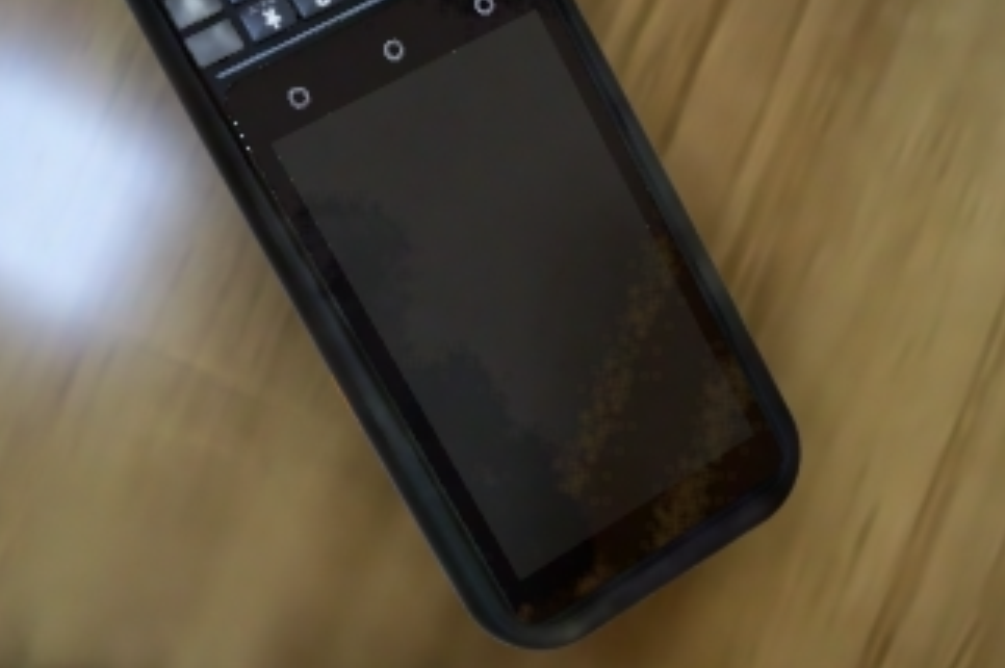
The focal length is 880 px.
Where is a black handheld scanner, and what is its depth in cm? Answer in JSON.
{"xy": [479, 266], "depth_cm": 15.4}
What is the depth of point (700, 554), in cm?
16.5
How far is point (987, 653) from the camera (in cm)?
21.6
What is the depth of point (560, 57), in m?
0.16
